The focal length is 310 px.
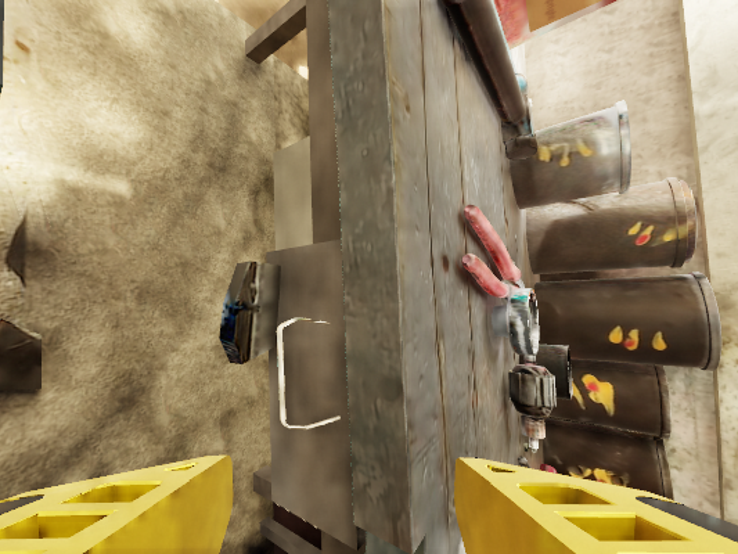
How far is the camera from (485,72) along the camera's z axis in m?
0.283

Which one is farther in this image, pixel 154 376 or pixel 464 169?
pixel 154 376

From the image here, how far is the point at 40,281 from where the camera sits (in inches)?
21.66

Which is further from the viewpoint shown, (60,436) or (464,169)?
(60,436)

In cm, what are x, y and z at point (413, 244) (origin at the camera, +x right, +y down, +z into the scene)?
(2.3, -1.7, 16.4)

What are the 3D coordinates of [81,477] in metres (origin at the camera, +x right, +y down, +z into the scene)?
(-0.566, 0.392, 0.581)

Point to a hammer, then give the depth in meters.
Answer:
(522, 146), 0.354 meters

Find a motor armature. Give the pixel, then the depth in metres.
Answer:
(528, 385), 0.295 metres

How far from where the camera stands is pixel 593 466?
444 millimetres

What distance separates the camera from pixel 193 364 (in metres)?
0.770

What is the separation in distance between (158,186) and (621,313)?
36.63 inches

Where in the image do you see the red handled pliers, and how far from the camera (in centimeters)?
(499, 256), 28.2 centimeters

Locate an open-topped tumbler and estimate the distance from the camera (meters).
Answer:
(605, 161), 0.354 meters

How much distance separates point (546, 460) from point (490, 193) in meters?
0.411

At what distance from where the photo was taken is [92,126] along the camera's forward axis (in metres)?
0.627

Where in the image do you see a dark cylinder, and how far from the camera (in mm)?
[644, 308], 411 mm

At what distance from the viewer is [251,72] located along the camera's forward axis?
97.2cm

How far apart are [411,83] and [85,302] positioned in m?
0.754

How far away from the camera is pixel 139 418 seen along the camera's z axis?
0.667 meters

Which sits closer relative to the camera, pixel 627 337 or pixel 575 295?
pixel 627 337

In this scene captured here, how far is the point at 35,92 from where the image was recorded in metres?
0.559

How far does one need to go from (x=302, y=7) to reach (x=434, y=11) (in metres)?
0.834
